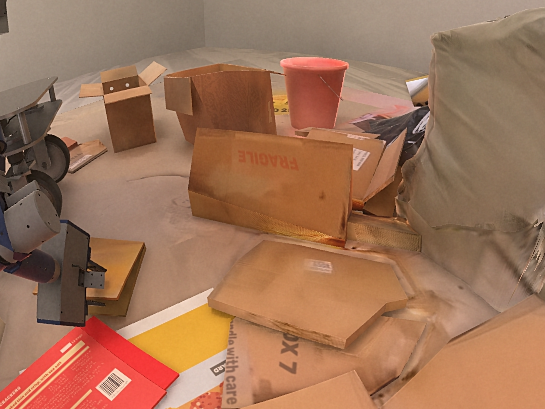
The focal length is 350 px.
From the viewpoint of this photo, point (46,166) is 0.997 m away.
The camera sees the flat brown carton located at (310,303) at a depth of 0.582 m.
Point (300,258) has a depth from the camera of 0.722 m.
The distance from the camera to point (216,186) is 0.830 m.
Point (529,255) has a depth from the camera of 0.478 m.
The estimated depth of point (282,178) from the camera is 0.780 m.
